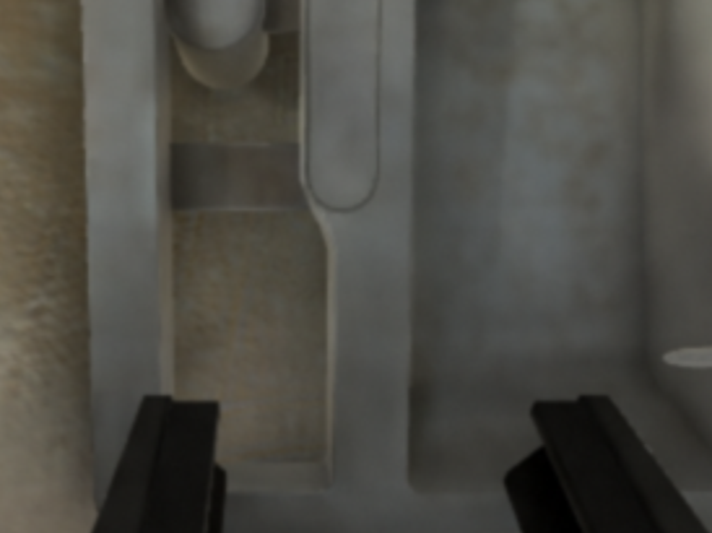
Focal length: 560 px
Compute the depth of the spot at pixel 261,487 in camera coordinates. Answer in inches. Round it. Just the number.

5

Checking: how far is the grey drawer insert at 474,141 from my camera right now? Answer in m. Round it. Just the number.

0.17

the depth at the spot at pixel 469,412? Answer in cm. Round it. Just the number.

15

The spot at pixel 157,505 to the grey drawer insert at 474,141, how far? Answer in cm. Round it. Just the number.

13

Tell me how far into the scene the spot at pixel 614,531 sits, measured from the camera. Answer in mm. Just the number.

76

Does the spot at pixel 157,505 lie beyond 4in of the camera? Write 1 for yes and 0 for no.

0

